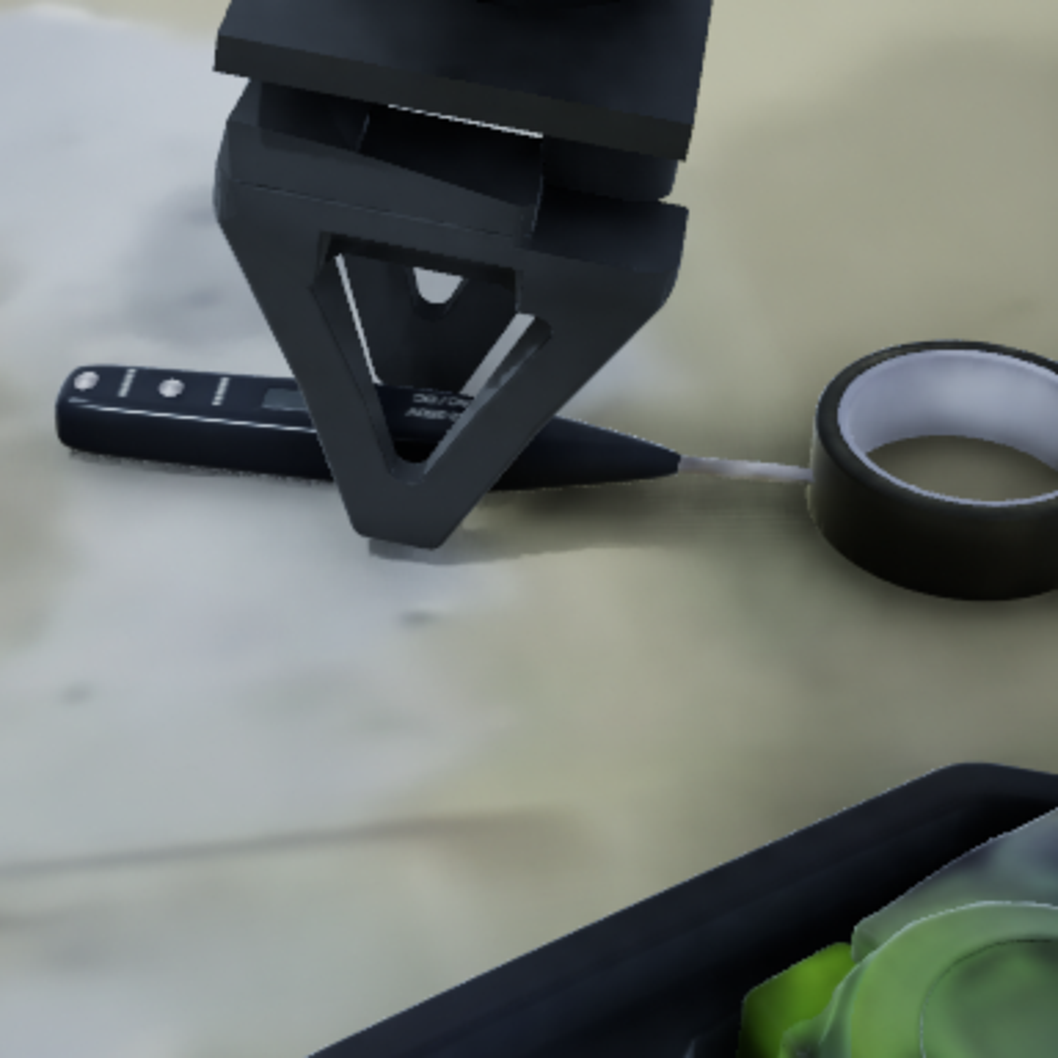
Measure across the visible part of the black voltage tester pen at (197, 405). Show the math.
Actual span ≈ 1.7 cm
Opposite edges: (191, 467), (201, 372)
Span in pixels = √((201 − 191)² + (467 − 372)²) = 96 px
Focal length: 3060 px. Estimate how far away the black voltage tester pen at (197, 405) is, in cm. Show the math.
Depth = focal length × actual span / span in pixels = 3060 × 1.7 / 96 = 54.2 cm
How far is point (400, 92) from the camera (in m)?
0.412
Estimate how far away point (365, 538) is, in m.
0.503
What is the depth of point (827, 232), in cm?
57.8
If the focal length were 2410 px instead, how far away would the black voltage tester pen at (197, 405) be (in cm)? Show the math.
Depth = focal length × actual span / span in pixels = 2410 × 1.7 / 96 = 42.7 cm
